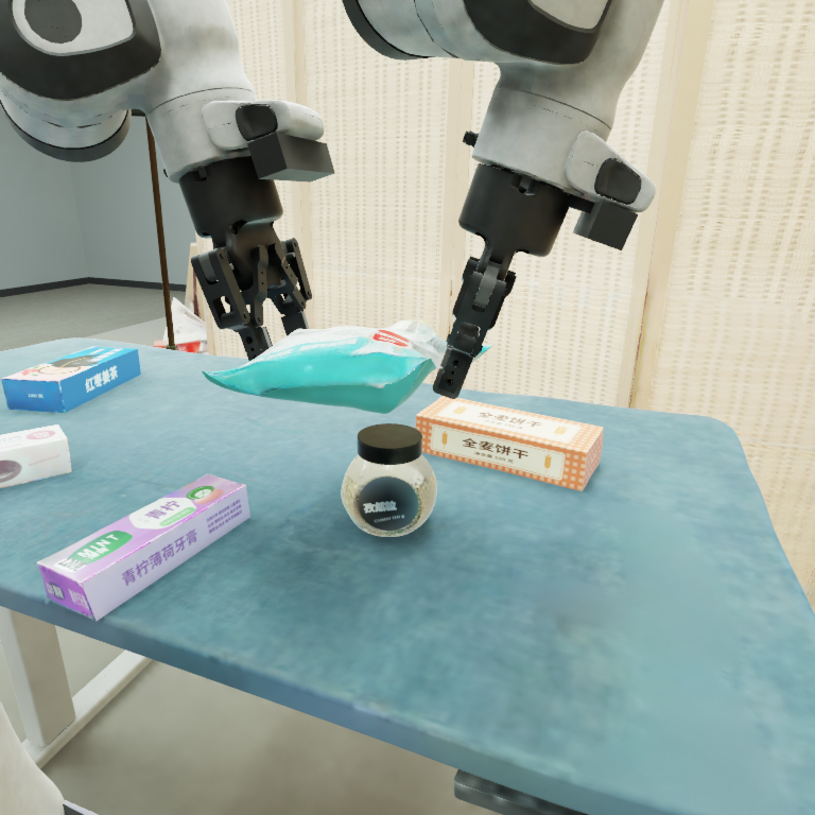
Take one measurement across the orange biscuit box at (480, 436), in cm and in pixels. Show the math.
Actual size ≈ 23.3 cm
Opposite edges: (416, 423), (599, 460)
Size in the image = sqrt((599 - 416)^2 + (460 - 423)^2) = 187 px
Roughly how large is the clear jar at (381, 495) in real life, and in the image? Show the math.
Actual size ≈ 9.5 cm
Opposite edges: (340, 495), (436, 495)
Size in the image = 436 - 340 = 96 px
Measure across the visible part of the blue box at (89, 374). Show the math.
Actual size ≈ 22.5 cm
Opposite edges: (6, 404), (138, 358)
Size in the image = sqrt((138 - 6)^2 + (404 - 358)^2) = 140 px
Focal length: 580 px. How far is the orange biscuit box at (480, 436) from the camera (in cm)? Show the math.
Distance from the camera = focal length * actual size / size in the image = 580 * 23.3 / 187 = 72.3 cm
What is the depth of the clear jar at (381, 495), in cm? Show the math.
Distance from the camera = focal length * actual size / size in the image = 580 * 9.5 / 96 = 57.4 cm
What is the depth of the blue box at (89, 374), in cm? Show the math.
Distance from the camera = focal length * actual size / size in the image = 580 * 22.5 / 140 = 93.2 cm
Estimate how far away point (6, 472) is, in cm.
65.7
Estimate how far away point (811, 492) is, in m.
1.28
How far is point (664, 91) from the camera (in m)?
1.08
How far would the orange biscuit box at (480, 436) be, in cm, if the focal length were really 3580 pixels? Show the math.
Distance from the camera = focal length * actual size / size in the image = 3580 * 23.3 / 187 = 446.1 cm
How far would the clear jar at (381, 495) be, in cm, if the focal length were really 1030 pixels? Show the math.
Distance from the camera = focal length * actual size / size in the image = 1030 * 9.5 / 96 = 101.9 cm
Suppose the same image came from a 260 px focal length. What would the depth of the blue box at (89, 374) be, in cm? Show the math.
Distance from the camera = focal length * actual size / size in the image = 260 * 22.5 / 140 = 41.8 cm
